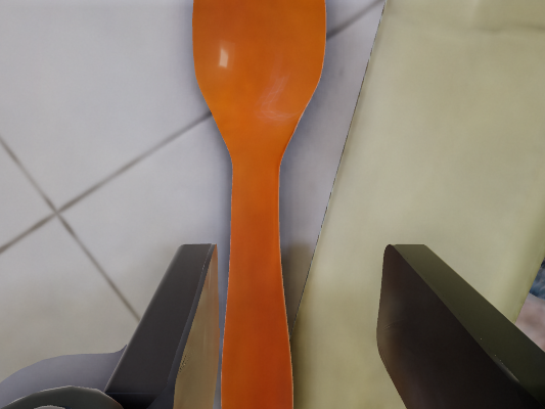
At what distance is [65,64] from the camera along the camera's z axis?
102 millimetres

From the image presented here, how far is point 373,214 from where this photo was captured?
0.111m

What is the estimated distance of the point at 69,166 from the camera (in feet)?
0.358

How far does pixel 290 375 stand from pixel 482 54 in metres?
0.102

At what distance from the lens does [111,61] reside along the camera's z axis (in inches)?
4.04

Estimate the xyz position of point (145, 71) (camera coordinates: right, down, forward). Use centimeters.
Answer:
(-3.4, -3.6, 10.3)

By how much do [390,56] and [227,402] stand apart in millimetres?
110

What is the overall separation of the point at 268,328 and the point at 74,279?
0.061 meters

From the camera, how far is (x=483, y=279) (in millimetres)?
108

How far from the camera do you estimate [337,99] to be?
0.106 metres

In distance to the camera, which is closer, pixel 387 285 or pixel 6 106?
pixel 387 285

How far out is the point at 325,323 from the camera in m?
0.120

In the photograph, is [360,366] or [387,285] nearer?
[387,285]

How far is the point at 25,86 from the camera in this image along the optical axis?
10.4cm

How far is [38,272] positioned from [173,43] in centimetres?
7.9

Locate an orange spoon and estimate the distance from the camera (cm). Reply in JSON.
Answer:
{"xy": [247, 82], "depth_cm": 10.1}

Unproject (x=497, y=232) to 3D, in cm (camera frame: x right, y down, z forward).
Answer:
(5.9, 0.7, 10.5)

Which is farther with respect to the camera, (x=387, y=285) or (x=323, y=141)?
(x=323, y=141)
